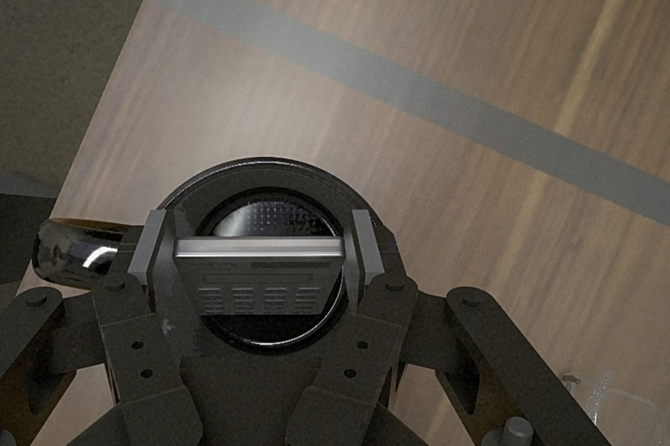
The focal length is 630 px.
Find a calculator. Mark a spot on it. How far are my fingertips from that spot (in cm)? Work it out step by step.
Where the fingertips would meet: at (259, 239), depth ~ 20.2 cm
Calculator: at (288, 286), depth ~ 23.0 cm
Forward = object depth - fingertip depth = 23.0 - 20.2 = 2.8 cm
Right of the fingertips ~ 1.0 cm
Down from the fingertips ~ 1.9 cm
Straight-line distance = sqrt(forward**2 + right**2 + down**2) = sqrt(2.8**2 + 1.0**2 + 1.9**2) = 3.5 cm
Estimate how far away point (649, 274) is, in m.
0.31
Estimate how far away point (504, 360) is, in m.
0.14
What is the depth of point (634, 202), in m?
0.32
